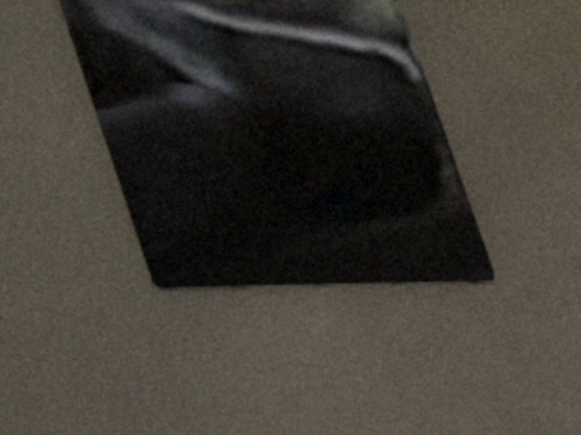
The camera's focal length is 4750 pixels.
| the spot at pixel (159,208) z distance from camera | 1039 millimeters. |
| the dark rectangular panel at (238,34) depth from viewpoint | 1060 millimeters. |
| the spot at pixel (166,231) depth (from camera) | 1036 millimeters. |
| the spot at pixel (214,34) depth from viewpoint | 1061 millimeters. |
| depth reading for the spot at pixel (204,94) | 1053 millimeters. |
| measured depth of the spot at pixel (393,241) | 1032 millimeters. |
| the spot at pixel (187,258) z-depth | 1032 millimeters. |
